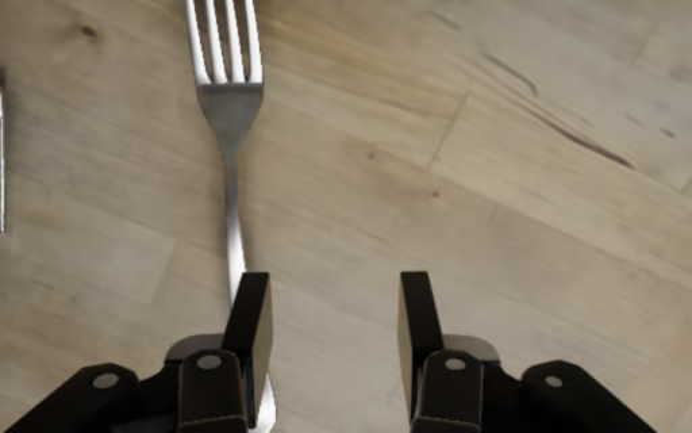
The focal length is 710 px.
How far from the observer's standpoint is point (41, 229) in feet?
0.920

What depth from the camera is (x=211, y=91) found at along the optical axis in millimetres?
260

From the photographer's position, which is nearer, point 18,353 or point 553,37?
point 553,37

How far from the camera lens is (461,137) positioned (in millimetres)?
268

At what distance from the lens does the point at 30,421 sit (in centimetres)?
12.5

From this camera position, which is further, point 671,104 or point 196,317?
point 196,317

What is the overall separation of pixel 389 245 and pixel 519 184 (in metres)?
0.056

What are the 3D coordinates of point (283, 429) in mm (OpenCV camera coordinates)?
(-28, 94, 314)

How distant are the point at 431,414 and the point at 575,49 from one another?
17.6cm

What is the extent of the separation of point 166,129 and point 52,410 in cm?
15.5

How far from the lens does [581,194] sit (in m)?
0.276

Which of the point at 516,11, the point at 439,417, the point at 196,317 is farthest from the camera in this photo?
the point at 196,317

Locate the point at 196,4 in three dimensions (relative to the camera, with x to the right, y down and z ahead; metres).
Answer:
(-0.053, -0.075, 0.251)

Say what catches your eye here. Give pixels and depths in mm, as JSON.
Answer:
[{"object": "silver fork", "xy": [227, 119], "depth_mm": 260}]

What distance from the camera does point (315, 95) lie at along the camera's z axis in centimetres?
26.3

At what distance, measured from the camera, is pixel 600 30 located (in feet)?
0.836

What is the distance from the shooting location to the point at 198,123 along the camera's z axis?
0.873 ft

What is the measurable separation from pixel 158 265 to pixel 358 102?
0.343ft
